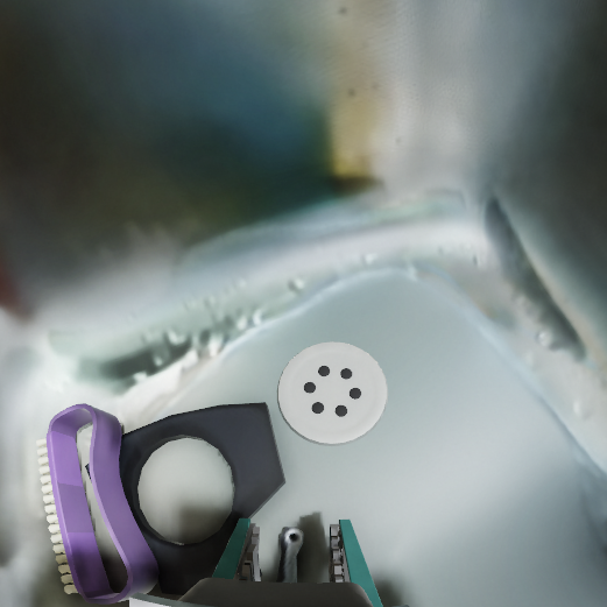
Along the viewing direction, how far away is the purple brush near column 64, row 446?
(A) 4.3cm
(B) 7.9cm
(C) 26.2cm
(D) 14.4cm
D
What distance is the slim grey bracket near column 293, row 550 from the camera at?
(A) 5.5cm
(B) 26.4cm
(C) 12.1cm
(D) 2.5cm
C
Estimate how far from the lens the surface at column 126, row 26 is.
(A) 18.4cm
(B) 9.6cm
B
how far away is the grey plate near column 244, row 457 from the camera in this shot
(A) 21.3cm
(B) 14.4cm
(C) 31.5cm
(D) 46.4cm
B
Could you estimate how far the surface at column 234, row 16 is from the camera?
(A) 11.1cm
(B) 6.6cm
(C) 18.6cm
A
Looking at this photo, what's the depth of the surface at column 353, row 300?
(A) 11.7cm
(B) 19.7cm
B
